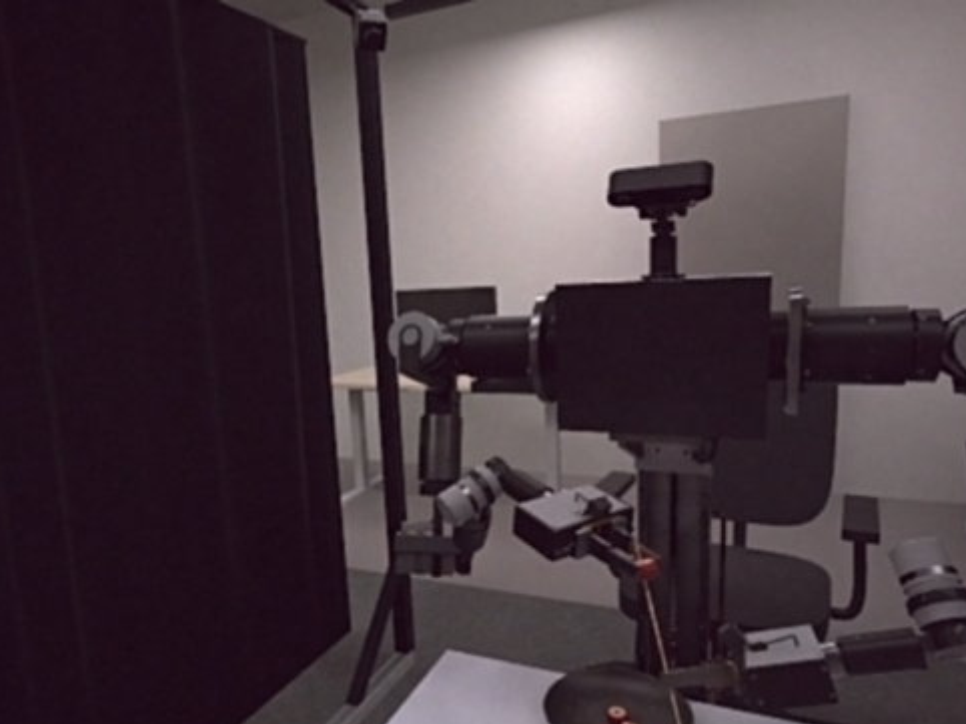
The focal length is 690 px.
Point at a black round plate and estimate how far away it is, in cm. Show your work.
Location: (570, 704)
Edge pixels: (545, 713), (693, 713)
Apparent size = 693 - 545 = 148 px
Actual size ≈ 20.7 cm
Distance = focal length × actual size / apparent size = 690 × 20.7 / 148 = 96.5 cm
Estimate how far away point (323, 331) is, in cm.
232.8
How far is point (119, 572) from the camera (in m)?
1.613
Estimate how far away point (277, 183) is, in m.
2.069
